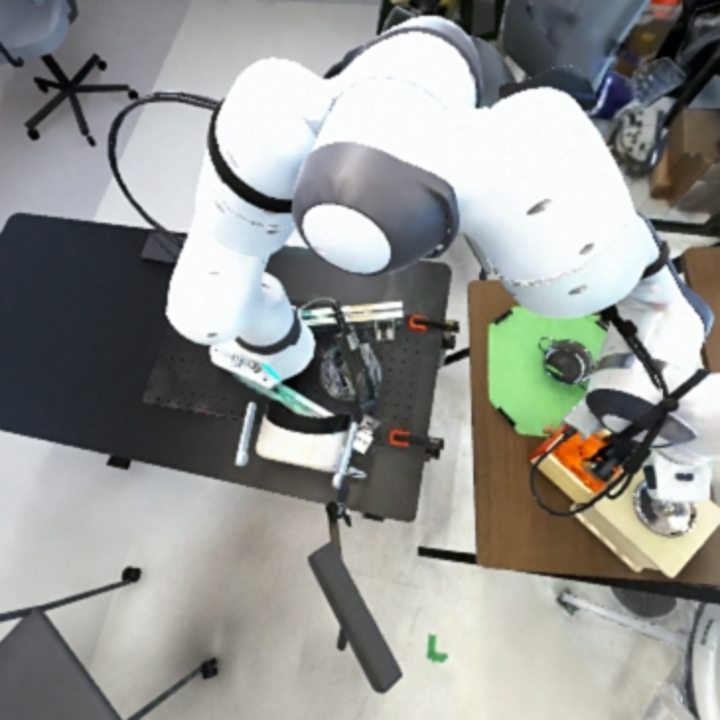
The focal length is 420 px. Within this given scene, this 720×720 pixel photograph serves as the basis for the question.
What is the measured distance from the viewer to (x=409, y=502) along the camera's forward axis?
84.2cm

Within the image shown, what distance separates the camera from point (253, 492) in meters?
1.577

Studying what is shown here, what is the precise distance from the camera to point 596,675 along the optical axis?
1295mm

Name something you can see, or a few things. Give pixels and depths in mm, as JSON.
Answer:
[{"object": "silver pot", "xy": [582, 363], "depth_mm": 929}]

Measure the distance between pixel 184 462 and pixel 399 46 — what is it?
837 mm

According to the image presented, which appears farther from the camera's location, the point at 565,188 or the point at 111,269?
the point at 111,269

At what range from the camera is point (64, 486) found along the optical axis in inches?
64.59

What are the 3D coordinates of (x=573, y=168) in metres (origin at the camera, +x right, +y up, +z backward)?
(0.137, 0.123, -0.284)

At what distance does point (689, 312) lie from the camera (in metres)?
0.486

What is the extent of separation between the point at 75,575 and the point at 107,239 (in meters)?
1.245

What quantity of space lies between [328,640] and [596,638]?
2.818ft

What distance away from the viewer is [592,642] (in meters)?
1.328

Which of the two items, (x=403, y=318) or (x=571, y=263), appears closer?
(x=571, y=263)

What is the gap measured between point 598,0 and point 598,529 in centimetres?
132.8

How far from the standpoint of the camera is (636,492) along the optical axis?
2.386ft

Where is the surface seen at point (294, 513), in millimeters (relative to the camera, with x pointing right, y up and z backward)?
(-244, -571, -1537)

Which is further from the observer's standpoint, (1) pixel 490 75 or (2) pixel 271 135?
(1) pixel 490 75

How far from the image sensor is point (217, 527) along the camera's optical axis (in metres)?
1.539
